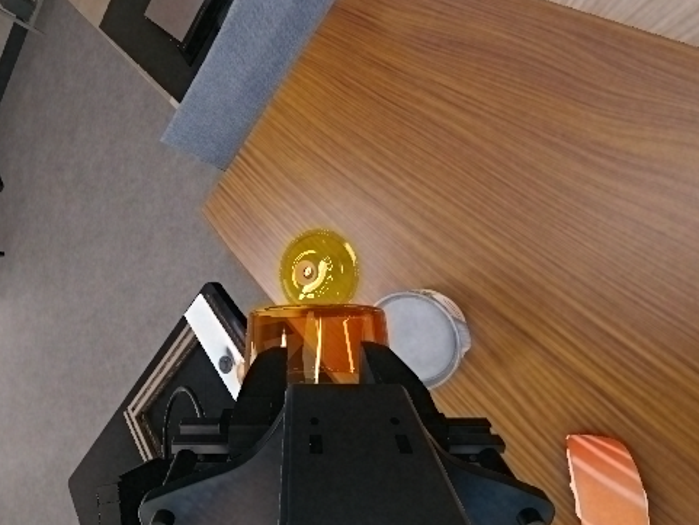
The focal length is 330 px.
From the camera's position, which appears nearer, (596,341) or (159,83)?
(596,341)

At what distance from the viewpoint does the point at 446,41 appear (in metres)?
0.287

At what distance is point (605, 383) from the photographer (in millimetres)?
247

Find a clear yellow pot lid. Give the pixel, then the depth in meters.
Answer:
(334, 271), 0.301 meters

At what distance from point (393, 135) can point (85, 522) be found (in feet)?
2.539

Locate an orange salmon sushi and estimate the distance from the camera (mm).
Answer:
[599,493], 226 mm

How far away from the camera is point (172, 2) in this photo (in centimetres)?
38.9

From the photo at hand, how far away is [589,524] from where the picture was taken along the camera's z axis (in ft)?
0.759

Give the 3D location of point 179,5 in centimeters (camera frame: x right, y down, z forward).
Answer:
(-23.3, -34.8, 38.2)

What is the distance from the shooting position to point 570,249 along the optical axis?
0.254 meters

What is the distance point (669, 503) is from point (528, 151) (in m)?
0.230

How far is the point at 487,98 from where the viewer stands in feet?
0.902

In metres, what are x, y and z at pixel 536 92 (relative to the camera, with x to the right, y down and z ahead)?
(0.134, -0.130, 0.263)

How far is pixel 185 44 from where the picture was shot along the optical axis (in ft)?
1.228

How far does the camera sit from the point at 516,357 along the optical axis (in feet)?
0.866

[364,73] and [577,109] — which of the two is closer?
[577,109]

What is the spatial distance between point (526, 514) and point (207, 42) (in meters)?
0.508

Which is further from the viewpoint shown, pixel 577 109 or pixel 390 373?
pixel 577 109

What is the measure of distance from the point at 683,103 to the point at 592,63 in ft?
0.190
